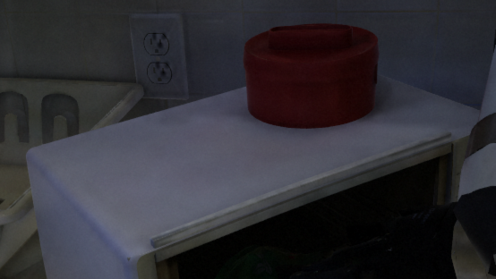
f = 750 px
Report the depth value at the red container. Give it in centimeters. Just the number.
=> 64.8
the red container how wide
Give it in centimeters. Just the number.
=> 11.5
